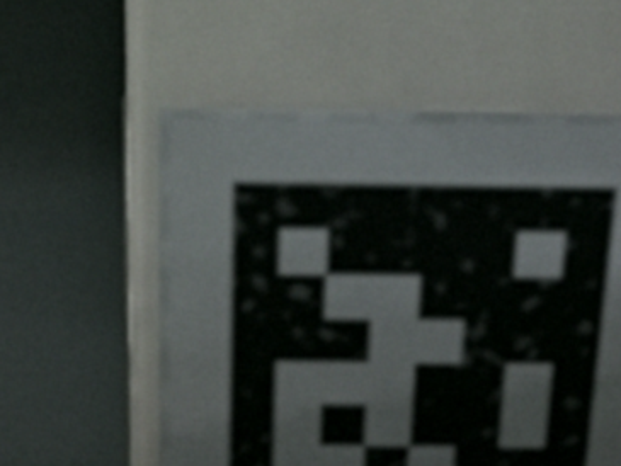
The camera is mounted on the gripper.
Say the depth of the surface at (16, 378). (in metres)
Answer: I'd estimate 0.112 metres.
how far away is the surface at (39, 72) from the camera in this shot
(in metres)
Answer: About 0.103 metres.
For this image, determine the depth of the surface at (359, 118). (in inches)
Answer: I'd estimate 2.1 inches.
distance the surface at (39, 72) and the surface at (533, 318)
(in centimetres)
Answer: Approximately 6.2 centimetres.
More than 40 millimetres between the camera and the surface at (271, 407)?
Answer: Yes
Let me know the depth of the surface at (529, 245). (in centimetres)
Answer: Maybe 5.7 centimetres.
